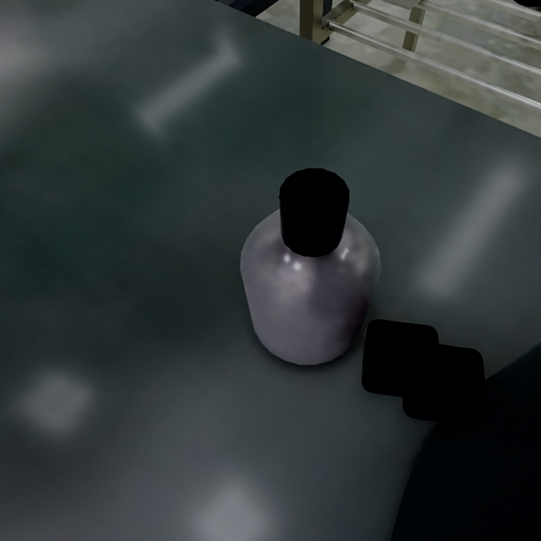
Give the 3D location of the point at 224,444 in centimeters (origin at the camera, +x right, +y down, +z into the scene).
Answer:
(-3.1, 12.0, 27.3)

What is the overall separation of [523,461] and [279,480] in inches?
6.67

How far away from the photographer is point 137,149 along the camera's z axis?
42.3cm

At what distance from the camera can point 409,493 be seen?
0.714ft

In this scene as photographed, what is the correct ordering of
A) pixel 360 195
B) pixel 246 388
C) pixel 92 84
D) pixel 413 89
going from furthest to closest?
pixel 92 84 → pixel 413 89 → pixel 360 195 → pixel 246 388

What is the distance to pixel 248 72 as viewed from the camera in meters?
0.479

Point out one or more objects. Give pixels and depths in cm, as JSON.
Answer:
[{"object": "metal rack", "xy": [316, 23], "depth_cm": 59.8}, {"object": "small bottle", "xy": [309, 308], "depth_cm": 21.8}]

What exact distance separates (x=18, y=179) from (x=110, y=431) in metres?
0.279

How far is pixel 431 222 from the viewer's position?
0.357 meters

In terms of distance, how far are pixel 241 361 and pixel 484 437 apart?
0.581 ft

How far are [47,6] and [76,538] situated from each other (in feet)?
2.154

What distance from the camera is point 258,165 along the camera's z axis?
1.322 feet

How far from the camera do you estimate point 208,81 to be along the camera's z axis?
0.474 metres

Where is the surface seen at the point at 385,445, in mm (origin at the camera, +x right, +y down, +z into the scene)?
(78, 119, 267)

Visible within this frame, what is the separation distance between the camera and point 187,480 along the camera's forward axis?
262 mm

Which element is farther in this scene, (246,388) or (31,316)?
(31,316)

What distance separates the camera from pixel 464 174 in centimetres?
38.4

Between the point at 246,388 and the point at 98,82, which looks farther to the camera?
the point at 98,82
